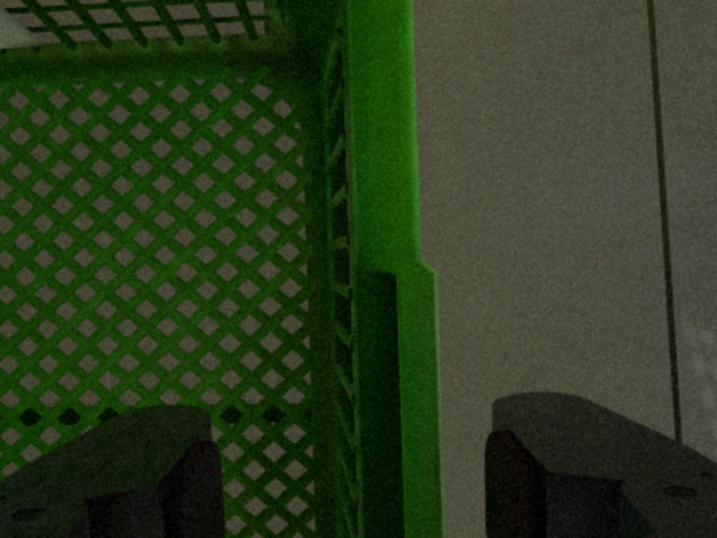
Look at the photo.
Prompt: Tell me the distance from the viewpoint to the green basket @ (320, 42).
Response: 26 centimeters or so.

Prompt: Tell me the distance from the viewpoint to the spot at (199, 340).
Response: 29 centimeters or so.

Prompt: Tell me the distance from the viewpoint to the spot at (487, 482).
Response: 20 centimeters or so.

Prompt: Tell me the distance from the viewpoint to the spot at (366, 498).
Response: 20 centimeters or so.

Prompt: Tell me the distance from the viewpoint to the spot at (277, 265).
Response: 29 centimeters or so.

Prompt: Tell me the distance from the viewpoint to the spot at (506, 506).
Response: 18 centimeters or so.

